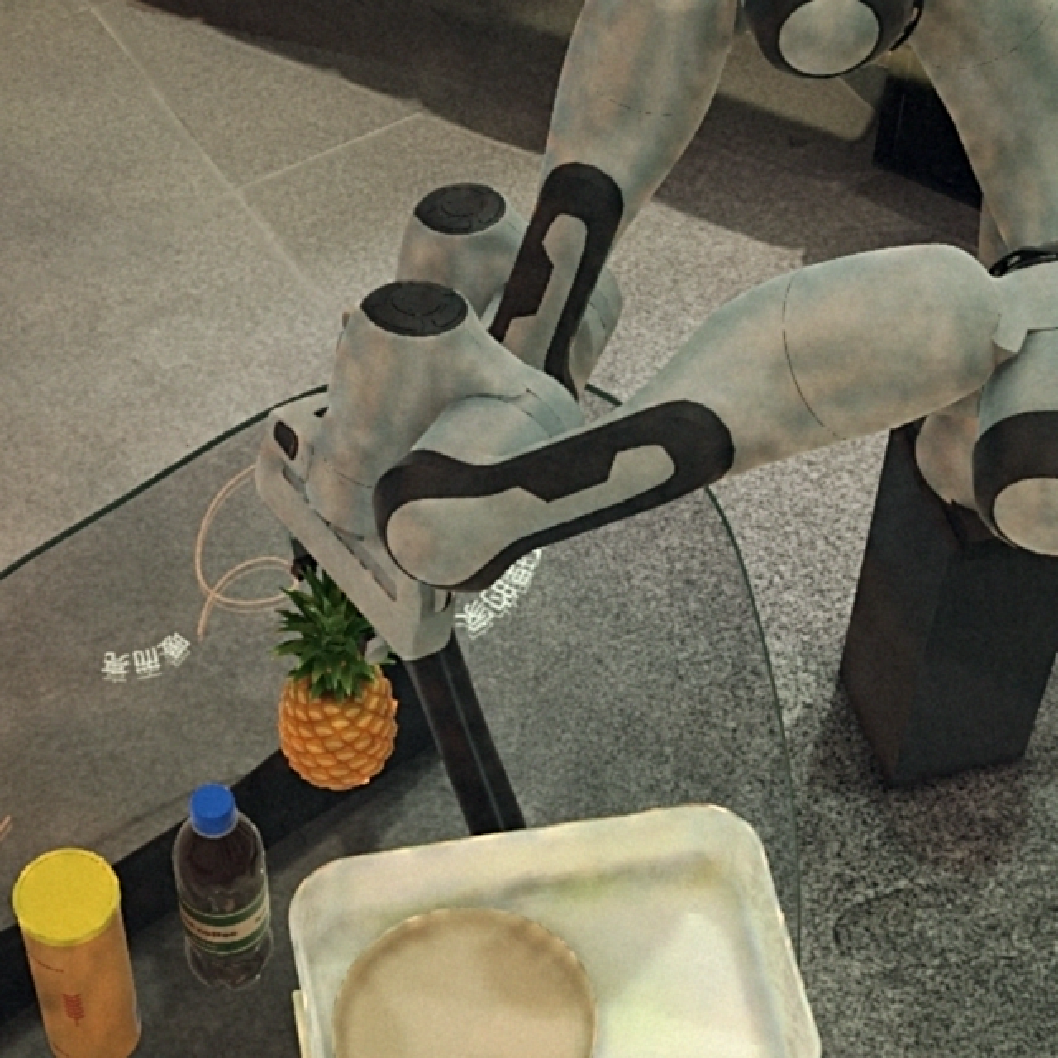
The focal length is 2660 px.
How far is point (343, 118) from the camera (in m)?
3.099
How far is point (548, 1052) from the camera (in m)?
1.945
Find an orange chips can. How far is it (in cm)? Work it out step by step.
Location: (53, 918)
Edge pixels: (30, 963), (127, 948)
Size in pixels = sqrt((127 - 30)^2 + (963 - 948)^2) = 98 px
Physical size: about 6.7 cm
Depth = focal length * physical size / size in pixels = 2660 * 6.7 / 98 = 181.9 cm
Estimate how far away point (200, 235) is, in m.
2.980
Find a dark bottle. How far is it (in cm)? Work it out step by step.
Location: (237, 873)
Edge pixels: (177, 891), (267, 882)
Size in pixels = sqrt((267 - 177)^2 + (891 - 882)^2) = 90 px
Physical size: about 6.4 cm
Depth = focal length * physical size / size in pixels = 2660 * 6.4 / 90 = 189.2 cm
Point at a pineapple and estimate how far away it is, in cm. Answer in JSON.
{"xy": [351, 729], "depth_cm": 201.1}
